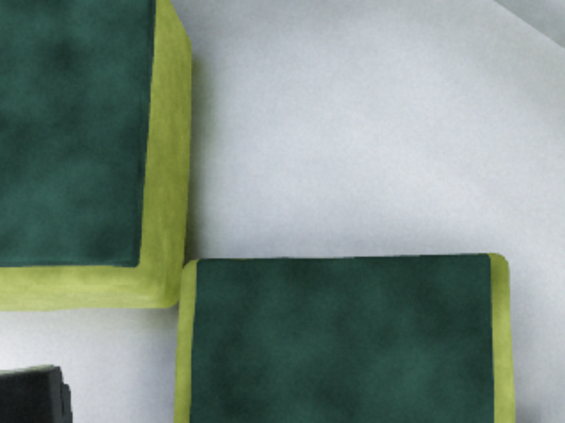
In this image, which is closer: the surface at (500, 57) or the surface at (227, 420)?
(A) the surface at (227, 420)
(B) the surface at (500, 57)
A
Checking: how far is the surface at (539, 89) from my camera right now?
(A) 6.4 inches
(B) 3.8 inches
A
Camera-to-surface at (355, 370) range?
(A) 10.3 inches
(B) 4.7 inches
B
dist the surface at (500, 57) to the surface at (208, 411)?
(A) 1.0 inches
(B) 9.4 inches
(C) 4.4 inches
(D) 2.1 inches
C
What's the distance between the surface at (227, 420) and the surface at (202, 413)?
0.2 inches
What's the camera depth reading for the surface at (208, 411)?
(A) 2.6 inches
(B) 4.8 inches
B
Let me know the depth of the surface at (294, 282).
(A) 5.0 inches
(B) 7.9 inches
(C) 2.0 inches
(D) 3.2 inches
A
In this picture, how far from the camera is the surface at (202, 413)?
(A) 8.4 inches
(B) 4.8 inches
B
